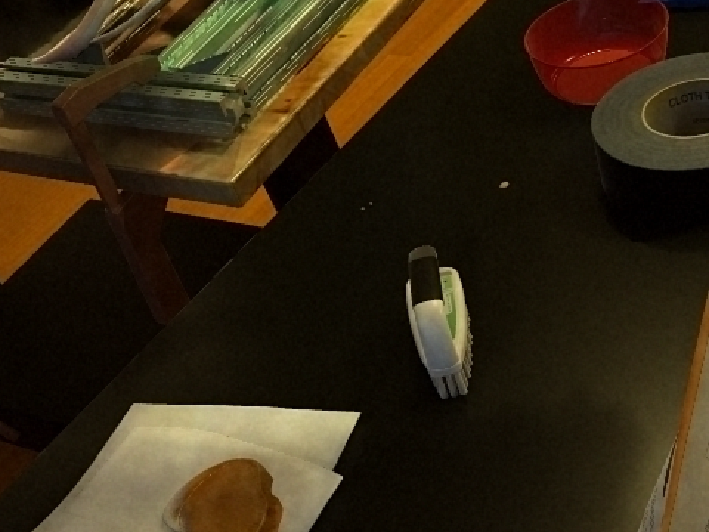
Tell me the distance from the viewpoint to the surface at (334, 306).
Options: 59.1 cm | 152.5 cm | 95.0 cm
95.0 cm

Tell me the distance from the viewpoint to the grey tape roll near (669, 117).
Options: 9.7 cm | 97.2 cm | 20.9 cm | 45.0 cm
97.2 cm

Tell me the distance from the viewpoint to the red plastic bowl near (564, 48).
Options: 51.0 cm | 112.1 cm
112.1 cm

